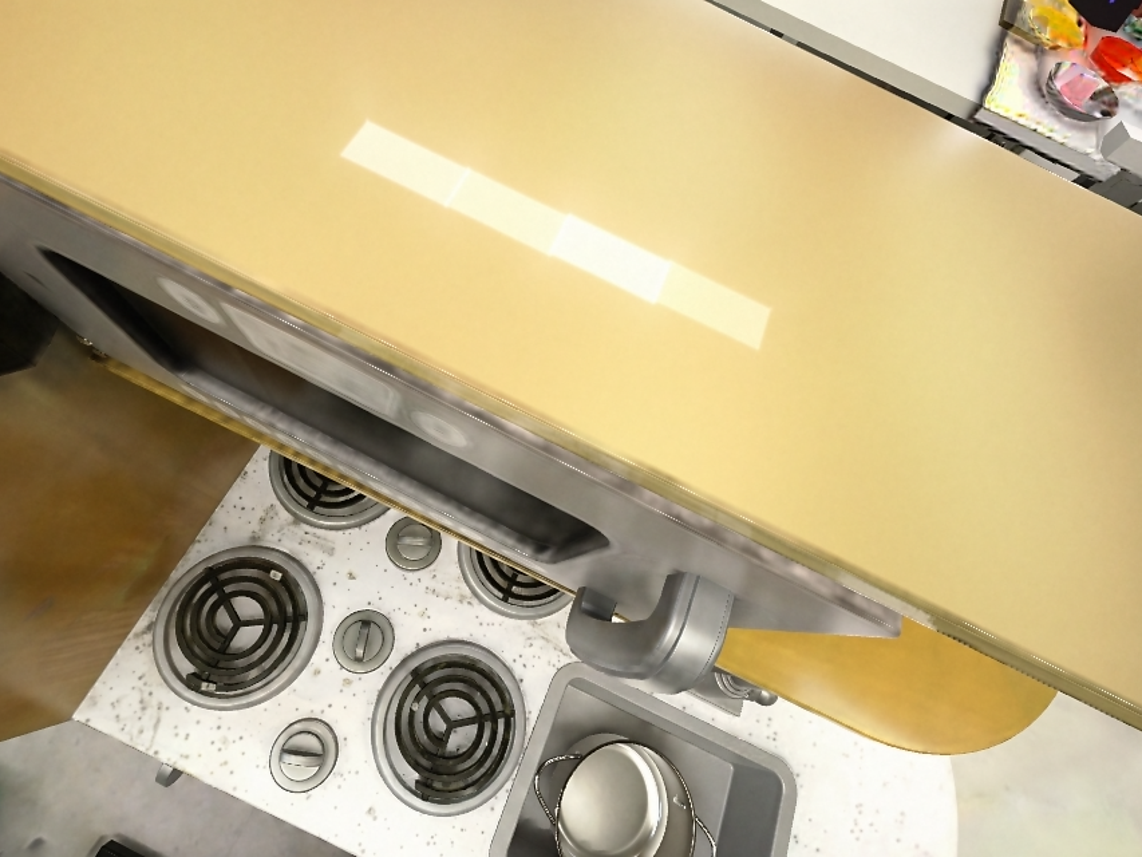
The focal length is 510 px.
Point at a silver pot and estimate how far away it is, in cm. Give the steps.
Location: (583, 810)
Opposite edges: (537, 795), (690, 795)
Size in the image = 690 − 537 = 153 px
Actual size ≈ 14.3 cm
Distance from the camera = focal length × actual size ÷ size in the image = 510 × 14.3 ÷ 153 = 47.7 cm
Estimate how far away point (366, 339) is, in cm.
10.6
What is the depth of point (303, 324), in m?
0.117
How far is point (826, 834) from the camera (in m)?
0.474
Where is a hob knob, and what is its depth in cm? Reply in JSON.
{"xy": [296, 761], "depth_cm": 40.8}
